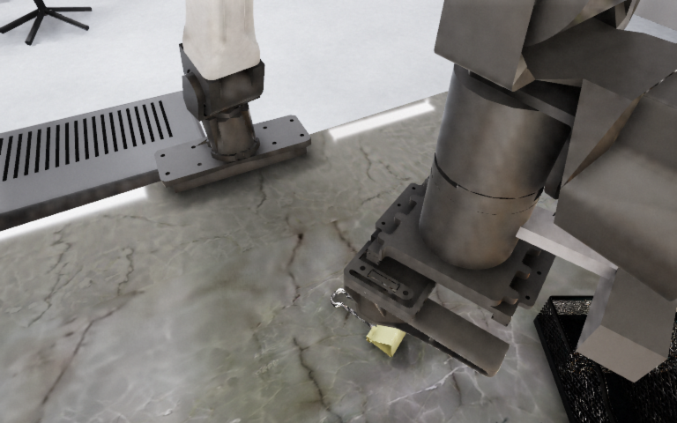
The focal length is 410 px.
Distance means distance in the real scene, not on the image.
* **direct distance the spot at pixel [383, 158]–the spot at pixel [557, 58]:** 41.5 centimetres.
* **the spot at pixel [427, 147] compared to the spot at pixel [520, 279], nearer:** The spot at pixel [520, 279].
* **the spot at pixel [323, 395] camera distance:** 34.5 centimetres.
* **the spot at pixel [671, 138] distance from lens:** 12.6 centimetres.
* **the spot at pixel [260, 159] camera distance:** 54.4 centimetres.
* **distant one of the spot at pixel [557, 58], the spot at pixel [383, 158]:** The spot at pixel [383, 158].
